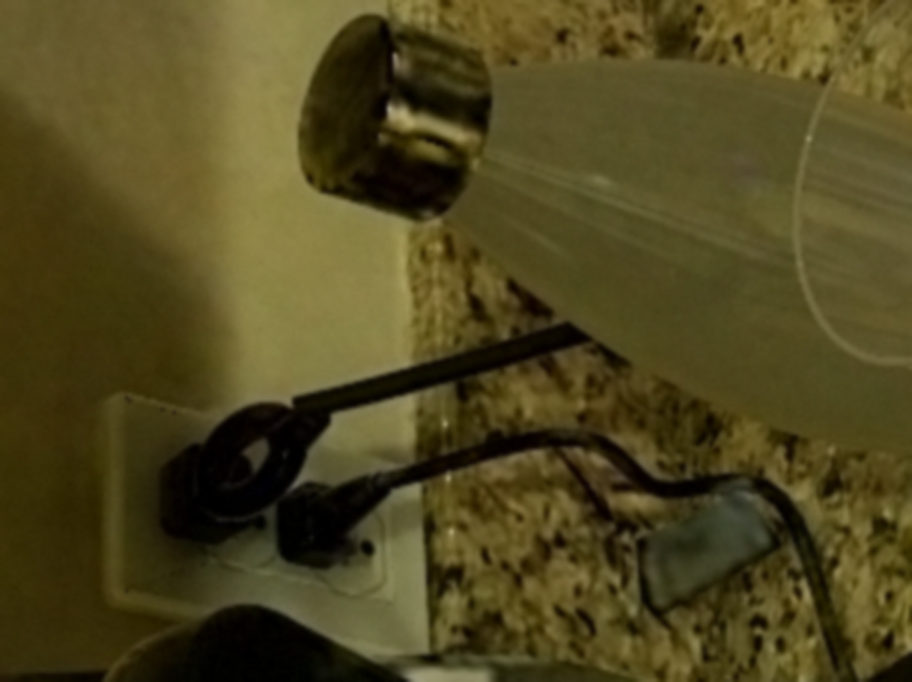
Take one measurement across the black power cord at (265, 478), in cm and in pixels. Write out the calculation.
Real size ≈ 6.3 cm
Opposite edges: (169, 458), (379, 503)
Size in the image = √((379 − 169)² + (503 − 458)²) = 215 px
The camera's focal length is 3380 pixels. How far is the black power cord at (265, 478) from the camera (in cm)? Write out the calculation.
Depth = focal length × real size ÷ size in the image = 3380 × 6.3 ÷ 215 = 99.0 cm
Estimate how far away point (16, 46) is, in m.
1.05
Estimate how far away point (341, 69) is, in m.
0.80
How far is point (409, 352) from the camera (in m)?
1.09
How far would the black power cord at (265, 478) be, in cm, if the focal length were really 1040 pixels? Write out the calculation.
Depth = focal length × real size ÷ size in the image = 1040 × 6.3 ÷ 215 = 30.5 cm
